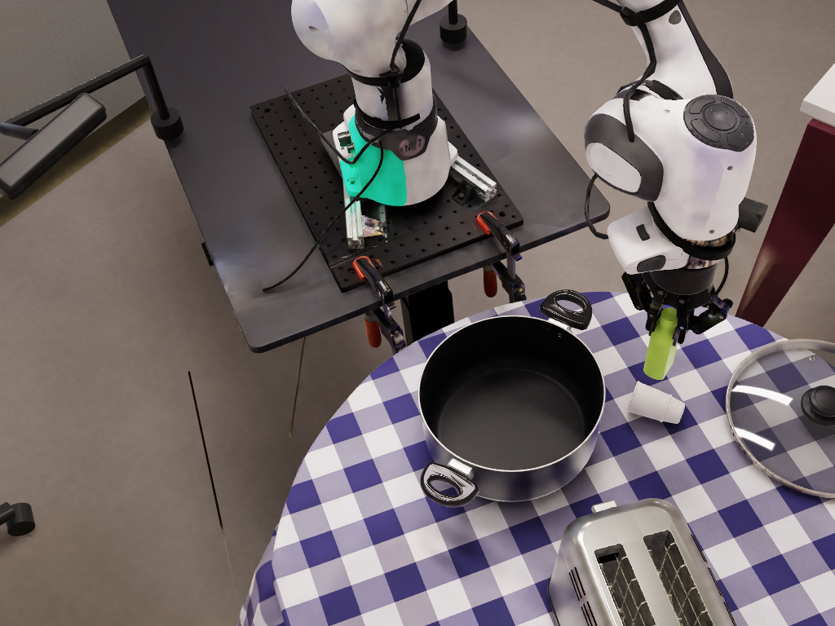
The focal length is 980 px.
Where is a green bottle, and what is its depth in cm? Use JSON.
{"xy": [660, 350], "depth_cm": 120.9}
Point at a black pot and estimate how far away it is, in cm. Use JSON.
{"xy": [523, 427], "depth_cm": 135.1}
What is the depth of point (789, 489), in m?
1.28
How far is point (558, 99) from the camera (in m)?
2.95
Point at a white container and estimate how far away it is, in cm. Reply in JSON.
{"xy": [659, 400], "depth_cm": 132.3}
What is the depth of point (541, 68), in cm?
303.7
